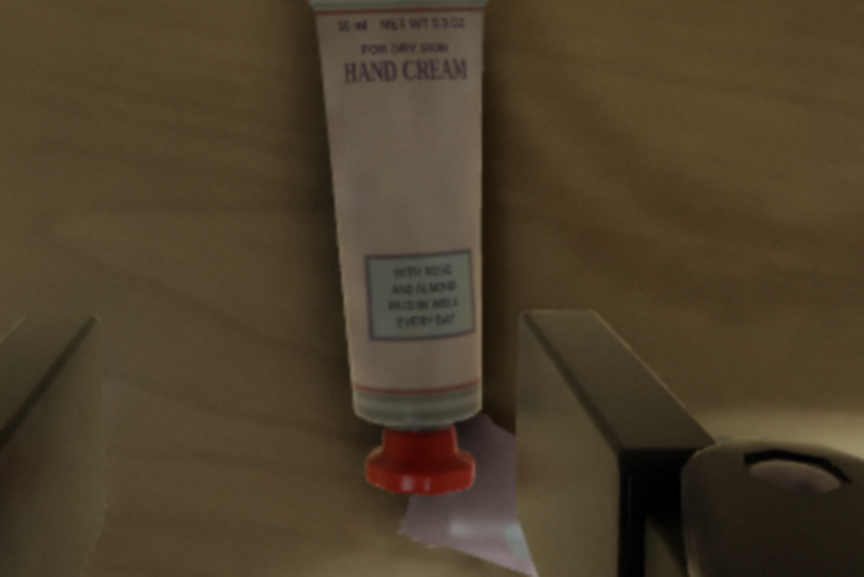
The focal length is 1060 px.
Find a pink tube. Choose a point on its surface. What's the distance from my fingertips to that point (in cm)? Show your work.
Where the fingertips would meet: at (310, 407), depth ≈ 10.6 cm
Pink tube: at (428, 356), depth ≈ 15.9 cm
Ahead = object depth - fingertip depth = 15.9 - 10.6 = 5.3 cm
Right of the fingertips ≈ 1.7 cm
Down from the fingertips ≈ 0.6 cm
Total distance = √(ahead² + right² + down²) = √(5.3² + 1.7² + 0.6²) = 5.6 cm
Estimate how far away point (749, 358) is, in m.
0.178
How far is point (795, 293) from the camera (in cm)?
17.7
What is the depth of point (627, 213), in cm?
17.6
